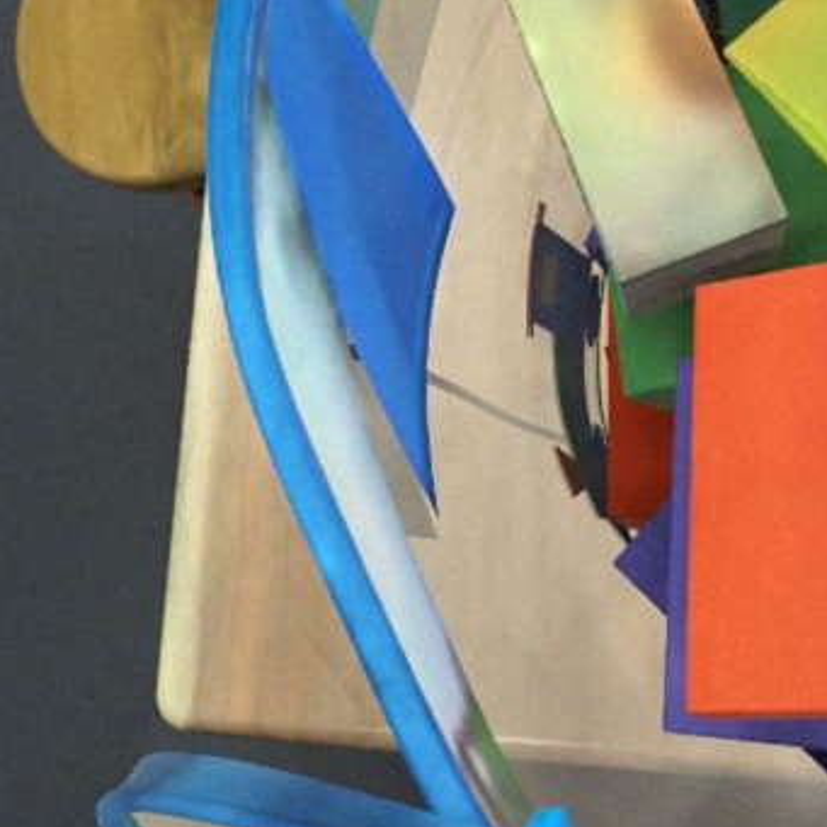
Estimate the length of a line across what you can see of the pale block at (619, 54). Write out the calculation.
Actual size ≈ 3.5 cm
Endpoints: (538, 86), (702, 22)
Size in pixels = √((702 - 538)² + (86 - 22)²) = 176 px
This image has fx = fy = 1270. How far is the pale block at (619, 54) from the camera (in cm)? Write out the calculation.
Depth = focal length × actual size / size in pixels = 1270 × 3.5 / 176 = 25.3 cm
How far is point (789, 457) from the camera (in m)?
0.212
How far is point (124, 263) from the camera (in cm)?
180.1
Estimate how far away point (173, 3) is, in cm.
102.1
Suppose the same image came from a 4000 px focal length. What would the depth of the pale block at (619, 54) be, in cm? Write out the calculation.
Depth = focal length × actual size / size in pixels = 4000 × 3.5 / 176 = 79.5 cm
